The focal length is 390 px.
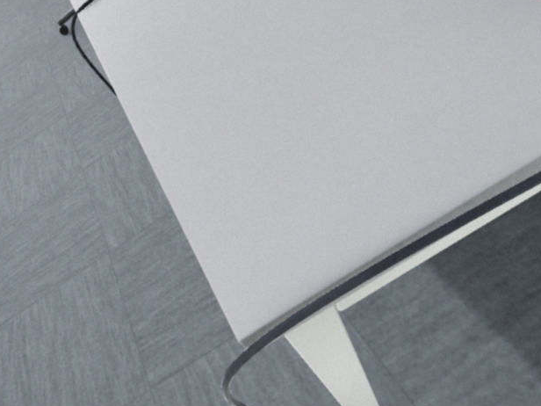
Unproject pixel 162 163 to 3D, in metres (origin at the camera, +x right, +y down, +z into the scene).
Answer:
(-0.090, -0.032, 0.317)

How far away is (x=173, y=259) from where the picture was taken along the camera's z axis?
114.5 centimetres

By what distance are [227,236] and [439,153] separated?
0.432 feet

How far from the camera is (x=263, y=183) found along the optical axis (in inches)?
10.70

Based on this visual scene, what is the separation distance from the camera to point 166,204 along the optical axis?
1.291 m

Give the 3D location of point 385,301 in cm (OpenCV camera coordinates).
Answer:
(24.6, 22.2, 90.8)

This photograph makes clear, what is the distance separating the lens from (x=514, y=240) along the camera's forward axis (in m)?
0.919

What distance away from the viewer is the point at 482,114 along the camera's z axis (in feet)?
0.831

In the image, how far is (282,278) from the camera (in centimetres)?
22.6

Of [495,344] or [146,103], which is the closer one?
[146,103]

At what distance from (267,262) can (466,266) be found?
79.7cm

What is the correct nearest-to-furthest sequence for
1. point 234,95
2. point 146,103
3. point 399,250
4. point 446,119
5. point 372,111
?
point 399,250
point 446,119
point 372,111
point 234,95
point 146,103

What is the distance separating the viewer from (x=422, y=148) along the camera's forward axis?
251 millimetres

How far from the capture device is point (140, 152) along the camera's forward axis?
1500 mm

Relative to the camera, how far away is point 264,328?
213 mm

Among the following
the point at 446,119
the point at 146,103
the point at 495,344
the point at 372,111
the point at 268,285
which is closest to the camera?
the point at 268,285

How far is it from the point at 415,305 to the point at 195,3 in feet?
2.400

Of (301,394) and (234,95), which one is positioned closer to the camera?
(234,95)

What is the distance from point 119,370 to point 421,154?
100.1 centimetres

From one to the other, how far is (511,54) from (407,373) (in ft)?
2.295

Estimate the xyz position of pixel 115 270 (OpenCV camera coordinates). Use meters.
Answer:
(-0.499, 0.216, 1.187)

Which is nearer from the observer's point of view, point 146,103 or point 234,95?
point 234,95

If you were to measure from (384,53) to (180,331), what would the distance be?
0.880m
